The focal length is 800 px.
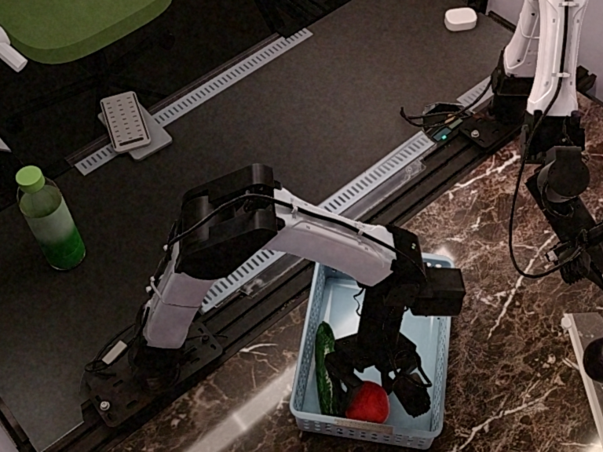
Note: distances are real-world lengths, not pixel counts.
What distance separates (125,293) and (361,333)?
43.5 cm

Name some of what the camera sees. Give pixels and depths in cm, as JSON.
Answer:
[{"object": "green bottle", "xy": [49, 231], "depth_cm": 124.6}, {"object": "white container", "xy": [465, 16], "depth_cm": 165.1}, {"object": "beige slab", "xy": [133, 130], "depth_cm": 149.6}, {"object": "grey slab", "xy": [160, 136], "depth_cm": 149.9}]

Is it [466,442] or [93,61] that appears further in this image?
[93,61]

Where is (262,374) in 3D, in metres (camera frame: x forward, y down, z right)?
(1.223, 0.227, -0.059)

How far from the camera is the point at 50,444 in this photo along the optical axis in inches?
45.87

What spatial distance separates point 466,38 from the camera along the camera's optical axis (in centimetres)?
164.5

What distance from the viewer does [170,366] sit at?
1.12 meters

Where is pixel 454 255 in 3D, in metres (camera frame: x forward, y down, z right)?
(1.339, 0.049, 0.257)

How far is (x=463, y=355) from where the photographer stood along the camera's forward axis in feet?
4.04

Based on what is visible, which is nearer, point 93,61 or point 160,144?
point 160,144

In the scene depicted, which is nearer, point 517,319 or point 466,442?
point 466,442

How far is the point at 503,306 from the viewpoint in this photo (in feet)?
4.20

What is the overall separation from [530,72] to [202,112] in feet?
2.00

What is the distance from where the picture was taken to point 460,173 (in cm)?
145.3

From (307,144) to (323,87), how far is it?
0.15 m

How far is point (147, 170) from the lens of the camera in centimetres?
146.4

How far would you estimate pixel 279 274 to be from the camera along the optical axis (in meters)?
1.32

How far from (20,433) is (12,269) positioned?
0.30 meters
